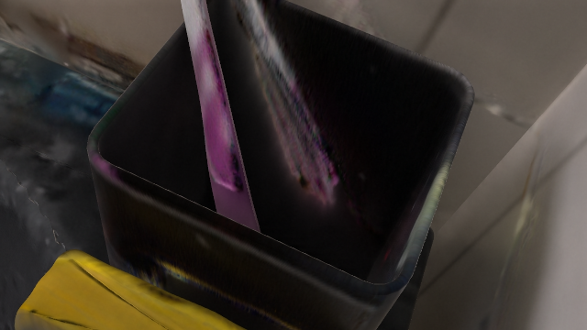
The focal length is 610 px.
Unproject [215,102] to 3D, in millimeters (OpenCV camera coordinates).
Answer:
(-20, -16, 160)

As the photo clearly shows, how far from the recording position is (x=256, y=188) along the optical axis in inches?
9.64

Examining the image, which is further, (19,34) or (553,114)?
(19,34)

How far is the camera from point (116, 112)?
0.474 feet

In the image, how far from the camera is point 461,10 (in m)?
0.192

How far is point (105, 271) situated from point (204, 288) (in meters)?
0.028

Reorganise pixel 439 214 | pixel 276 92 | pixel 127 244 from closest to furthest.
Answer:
1. pixel 127 244
2. pixel 276 92
3. pixel 439 214

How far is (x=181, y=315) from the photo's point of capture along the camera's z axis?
0.457 ft

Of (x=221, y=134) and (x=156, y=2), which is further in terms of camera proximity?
(x=156, y=2)

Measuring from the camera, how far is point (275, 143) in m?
0.219

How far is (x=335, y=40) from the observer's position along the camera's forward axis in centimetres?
17.5

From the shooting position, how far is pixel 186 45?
167 mm

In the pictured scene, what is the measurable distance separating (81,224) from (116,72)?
0.071m

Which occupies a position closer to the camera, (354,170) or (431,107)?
(431,107)

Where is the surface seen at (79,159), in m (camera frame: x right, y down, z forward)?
(-0.096, -0.002, 0.272)

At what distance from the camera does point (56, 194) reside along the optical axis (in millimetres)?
262

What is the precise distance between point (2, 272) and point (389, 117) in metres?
0.221

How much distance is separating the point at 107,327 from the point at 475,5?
5.53 inches

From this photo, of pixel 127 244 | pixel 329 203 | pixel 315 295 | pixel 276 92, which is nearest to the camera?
pixel 315 295

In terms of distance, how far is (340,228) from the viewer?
24.1 centimetres

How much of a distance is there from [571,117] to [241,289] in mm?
111

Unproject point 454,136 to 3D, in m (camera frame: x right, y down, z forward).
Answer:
(0.041, -0.007, 0.154)

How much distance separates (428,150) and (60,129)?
6.64 inches
